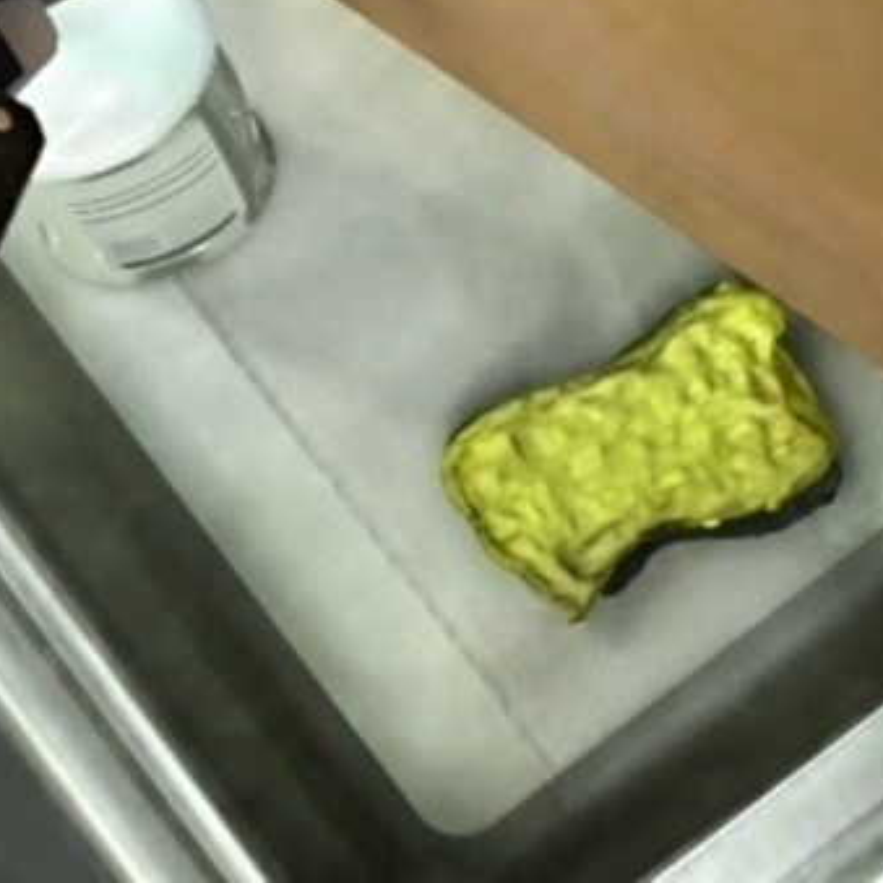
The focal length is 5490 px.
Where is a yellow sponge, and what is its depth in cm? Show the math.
Pixel: (644, 423)
Endpoints: (484, 552), (804, 375)
Apparent span = sqrt((804 - 484)^2 + (552 - 375)^2) = 366 px
True span ≈ 10.2 cm
Distance = focal length * true span / apparent span = 5490 * 10.2 / 366 = 153.0 cm
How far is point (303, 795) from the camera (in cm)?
152.3
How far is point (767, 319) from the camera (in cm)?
151.3
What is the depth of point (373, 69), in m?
1.574
